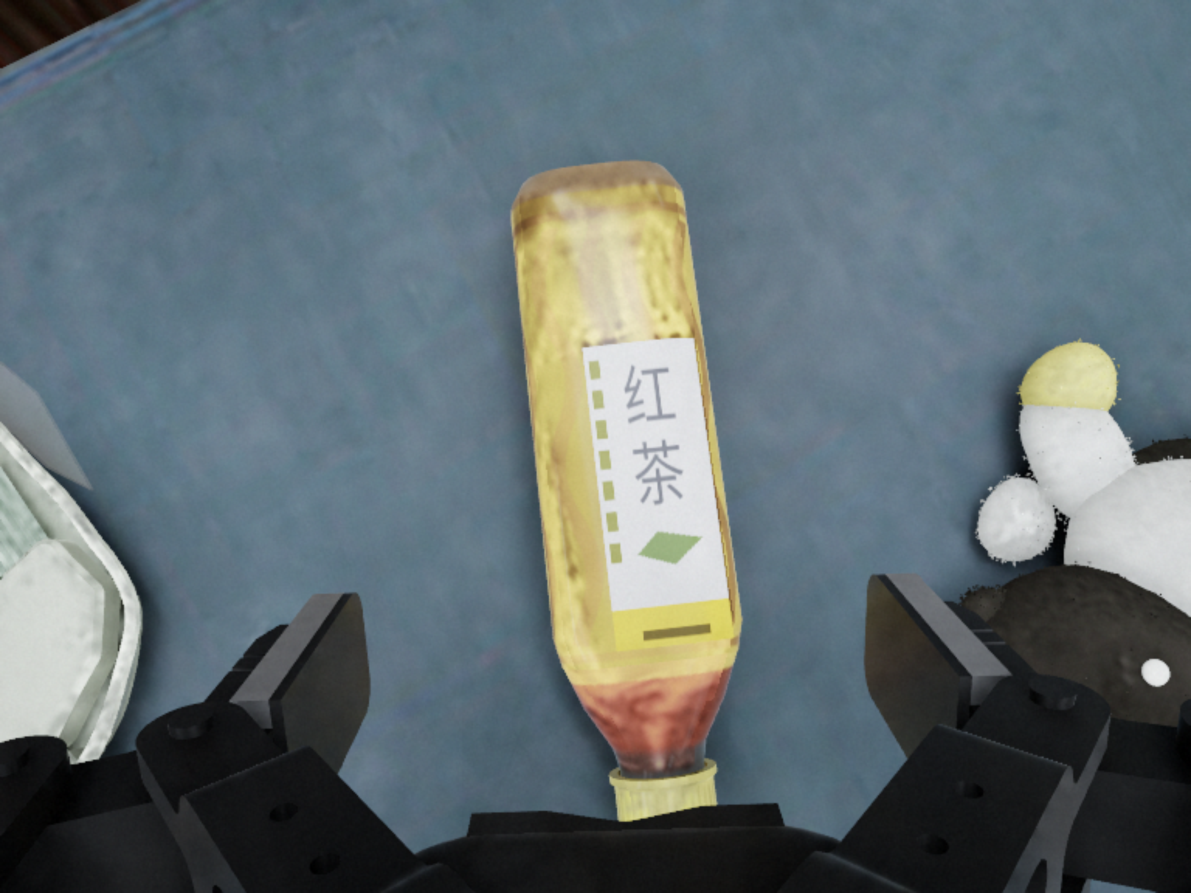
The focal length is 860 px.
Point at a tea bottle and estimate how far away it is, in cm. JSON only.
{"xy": [616, 444], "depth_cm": 25.4}
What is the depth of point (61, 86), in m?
0.339
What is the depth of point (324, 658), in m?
0.126
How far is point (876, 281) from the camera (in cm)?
32.3
